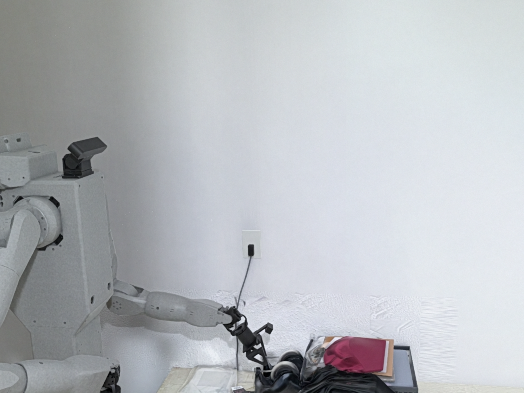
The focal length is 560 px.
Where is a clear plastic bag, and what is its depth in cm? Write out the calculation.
Location: (214, 377)
Edge pixels: (200, 378), (229, 380)
Span in pixels = √((229 - 200)² + (380 - 378)²) = 29 px
Physical span ≈ 11.9 cm
Distance = focal length × physical span / span in pixels = 560 × 11.9 / 29 = 229.8 cm
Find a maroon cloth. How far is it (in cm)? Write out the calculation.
Location: (344, 348)
Edge pixels: (325, 351), (384, 357)
Span in pixels = √((384 - 325)² + (357 - 351)²) = 59 px
Physical span ≈ 21.3 cm
Distance = focal length × physical span / span in pixels = 560 × 21.3 / 59 = 202.2 cm
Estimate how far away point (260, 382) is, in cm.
211.9
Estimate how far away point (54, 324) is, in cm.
177.2
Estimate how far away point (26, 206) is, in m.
1.629
